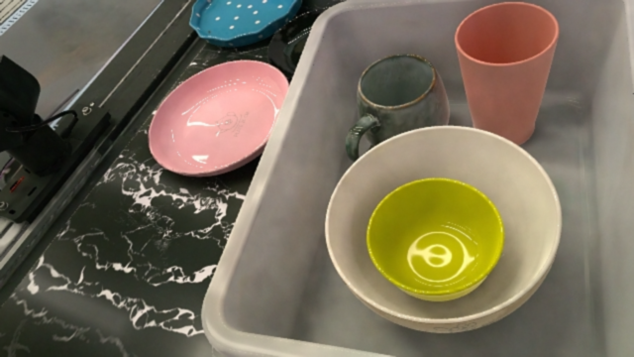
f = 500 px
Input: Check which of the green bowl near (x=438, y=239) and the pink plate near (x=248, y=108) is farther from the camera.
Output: the pink plate
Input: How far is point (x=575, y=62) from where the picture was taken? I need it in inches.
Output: approx. 20.6 inches
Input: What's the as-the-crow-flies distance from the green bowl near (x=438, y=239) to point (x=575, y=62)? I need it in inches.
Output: approx. 9.5 inches
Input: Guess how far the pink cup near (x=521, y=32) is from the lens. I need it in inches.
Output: approx. 19.3 inches
